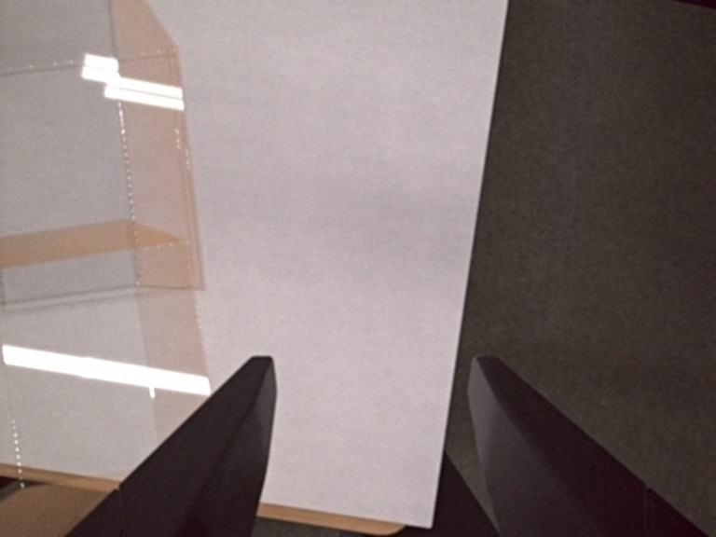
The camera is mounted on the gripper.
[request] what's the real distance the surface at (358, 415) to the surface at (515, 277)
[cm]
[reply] 80.4 centimetres
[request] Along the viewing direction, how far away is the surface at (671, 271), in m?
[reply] 1.055 metres
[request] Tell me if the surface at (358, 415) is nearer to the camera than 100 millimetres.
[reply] nope
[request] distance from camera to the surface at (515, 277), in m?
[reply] 1.042 metres
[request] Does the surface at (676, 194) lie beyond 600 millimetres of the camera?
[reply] yep
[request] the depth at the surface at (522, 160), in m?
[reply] 1.061 metres
